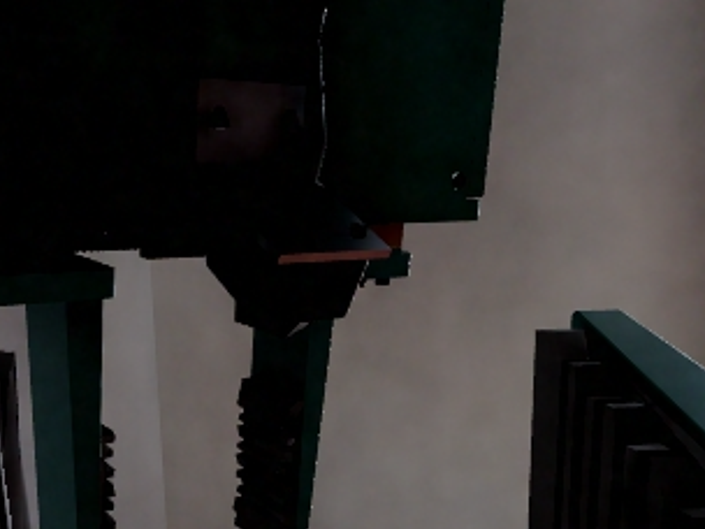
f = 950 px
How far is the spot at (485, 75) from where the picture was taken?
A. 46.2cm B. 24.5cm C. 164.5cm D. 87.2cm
B.
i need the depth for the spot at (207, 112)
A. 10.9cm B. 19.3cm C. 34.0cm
B.
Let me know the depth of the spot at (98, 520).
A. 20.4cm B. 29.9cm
A.
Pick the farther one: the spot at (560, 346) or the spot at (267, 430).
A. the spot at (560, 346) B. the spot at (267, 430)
B.
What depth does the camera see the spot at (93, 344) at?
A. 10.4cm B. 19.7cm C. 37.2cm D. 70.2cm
B.
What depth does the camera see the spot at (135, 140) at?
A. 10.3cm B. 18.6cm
B.
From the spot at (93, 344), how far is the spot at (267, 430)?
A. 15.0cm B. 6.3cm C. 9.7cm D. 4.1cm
B.
